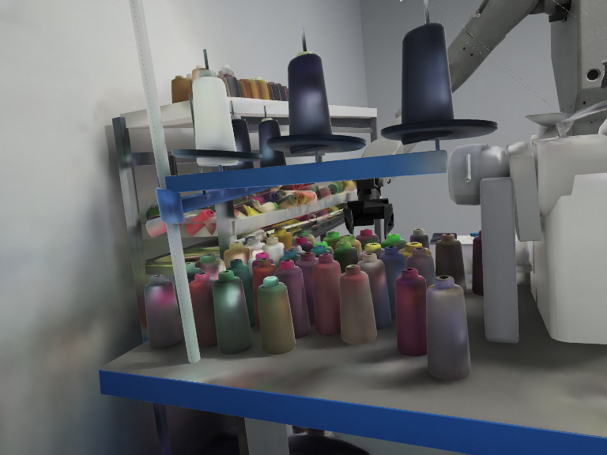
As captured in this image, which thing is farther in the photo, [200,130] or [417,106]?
[200,130]

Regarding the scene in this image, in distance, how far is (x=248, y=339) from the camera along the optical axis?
73.3 centimetres

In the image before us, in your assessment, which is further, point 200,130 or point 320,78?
point 200,130

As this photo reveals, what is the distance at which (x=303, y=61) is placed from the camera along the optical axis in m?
0.521

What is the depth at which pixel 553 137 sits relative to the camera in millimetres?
678

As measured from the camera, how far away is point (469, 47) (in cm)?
129.6

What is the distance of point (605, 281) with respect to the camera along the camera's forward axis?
603mm

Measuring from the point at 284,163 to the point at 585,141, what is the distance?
591mm

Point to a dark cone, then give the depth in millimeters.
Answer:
[422, 52], 455 millimeters

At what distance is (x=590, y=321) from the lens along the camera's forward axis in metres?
0.620

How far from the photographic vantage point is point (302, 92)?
0.522m

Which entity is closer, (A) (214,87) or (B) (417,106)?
(B) (417,106)

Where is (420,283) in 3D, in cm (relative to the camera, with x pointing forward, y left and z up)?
(63.4, -17.0, -8.2)

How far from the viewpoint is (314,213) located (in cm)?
159.4

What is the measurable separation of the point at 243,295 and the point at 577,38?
1.051 meters

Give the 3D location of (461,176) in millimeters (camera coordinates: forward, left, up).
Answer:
(693, -251, 81)

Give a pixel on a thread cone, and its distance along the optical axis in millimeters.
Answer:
(442,302), 558 millimeters

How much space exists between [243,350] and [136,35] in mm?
509

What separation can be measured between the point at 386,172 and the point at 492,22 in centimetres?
100.2
